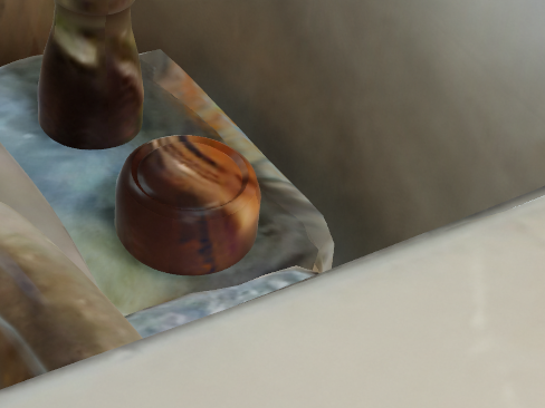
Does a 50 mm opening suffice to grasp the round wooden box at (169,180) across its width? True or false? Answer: false
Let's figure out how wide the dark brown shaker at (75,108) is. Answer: 49 mm
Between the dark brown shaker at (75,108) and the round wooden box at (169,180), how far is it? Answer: 79 mm
